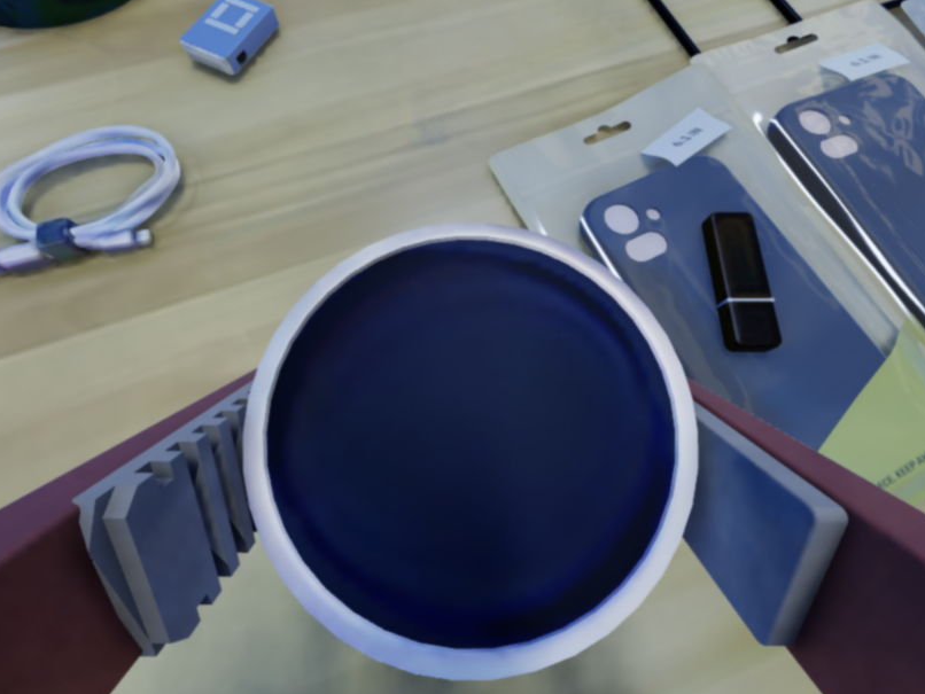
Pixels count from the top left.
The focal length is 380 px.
Input: Quick one: fingertip distance to the dark phone case packet at <876, 130>?
(A) 52 cm
(B) 24 cm
Output: B
Input: Side offset from my fingertips to the black usb stick?
(A) left: 11 cm
(B) right: 11 cm
Output: B
Input: Find how much the white coiled cable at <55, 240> is above or below the end effector axis, per the wrist camera.
(A) up: 3 cm
(B) down: 3 cm
Output: A
Input: The gripper should point straight at the small blue box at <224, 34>. How far must it move in each in-plane direction?
(A) right: 12 cm, then up: 13 cm
(B) right: 12 cm, then down: 13 cm
(C) left: 12 cm, then down: 13 cm
(D) left: 12 cm, then up: 13 cm
Output: D
Input: how far in front of the tool tip is the white coiled cable, along the approach
(A) 10 cm
(B) 16 cm
Output: A
Input: Teleop check — nudging the hand 20 cm forward, would it still be short of the black usb stick?
(A) Yes
(B) No
Output: B
